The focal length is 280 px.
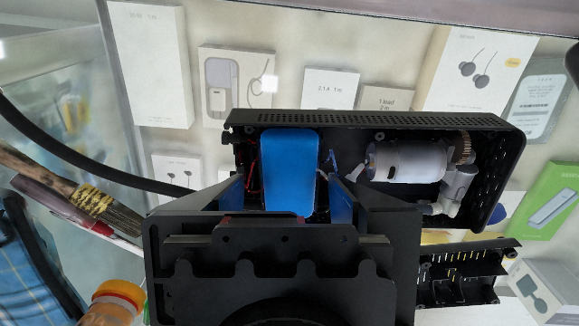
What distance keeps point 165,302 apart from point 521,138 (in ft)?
0.68

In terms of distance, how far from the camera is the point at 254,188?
0.24 m

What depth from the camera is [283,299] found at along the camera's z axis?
92 mm

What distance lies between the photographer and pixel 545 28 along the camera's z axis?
6.72 inches

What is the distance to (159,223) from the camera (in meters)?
0.11

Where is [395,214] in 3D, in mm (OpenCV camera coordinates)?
(42, 20, 112)

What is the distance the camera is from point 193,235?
10.5cm

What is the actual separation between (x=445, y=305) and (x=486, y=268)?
60mm

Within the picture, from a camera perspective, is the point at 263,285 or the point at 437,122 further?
the point at 437,122

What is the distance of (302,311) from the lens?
0.286 ft

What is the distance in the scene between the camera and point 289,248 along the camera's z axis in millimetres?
96

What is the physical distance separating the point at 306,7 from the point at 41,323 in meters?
0.35

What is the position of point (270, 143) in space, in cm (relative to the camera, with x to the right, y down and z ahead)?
(-1.2, -1.2, 16.9)

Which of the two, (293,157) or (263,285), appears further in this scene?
(293,157)

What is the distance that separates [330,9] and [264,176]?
110mm

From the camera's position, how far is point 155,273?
112 mm

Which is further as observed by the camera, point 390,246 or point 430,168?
point 430,168

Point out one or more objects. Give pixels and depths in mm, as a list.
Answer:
- black hose (39,137): 185 mm
- black plastic case (485,295): 293 mm
- paintbrush (108,204): 235 mm
